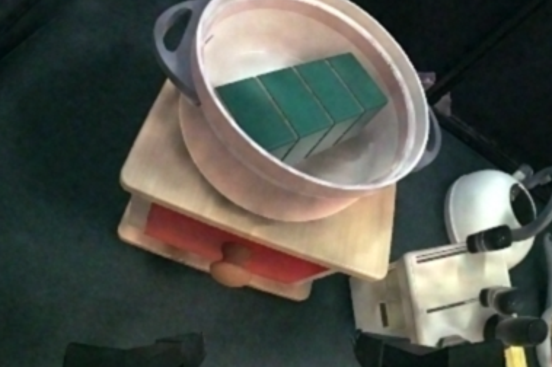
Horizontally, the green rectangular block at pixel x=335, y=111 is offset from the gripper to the right.
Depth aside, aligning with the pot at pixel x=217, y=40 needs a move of 0.03 m to the left and 0.15 m up.
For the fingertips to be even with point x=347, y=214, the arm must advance 0.05 m.
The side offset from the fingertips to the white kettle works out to 0.23 m to the right.
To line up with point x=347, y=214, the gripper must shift right.
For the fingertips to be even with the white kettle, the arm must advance 0.19 m.
